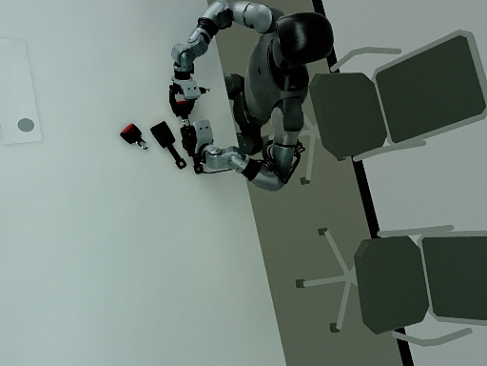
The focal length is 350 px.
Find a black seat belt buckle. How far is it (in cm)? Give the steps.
Pixel: (161, 135)
Edges: (156, 124), (185, 167)
Span in pixels = sqrt((185 - 156)**2 + (167 - 124)**2) = 52 px
Physical span ~ 15.8 cm
Depth = focal length * physical span / span in pixels = 350 * 15.8 / 52 = 106.3 cm
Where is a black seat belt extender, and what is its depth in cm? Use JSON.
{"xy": [131, 134], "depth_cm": 105.7}
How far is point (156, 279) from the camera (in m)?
1.046
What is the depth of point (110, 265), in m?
0.999
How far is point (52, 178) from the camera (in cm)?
97.4
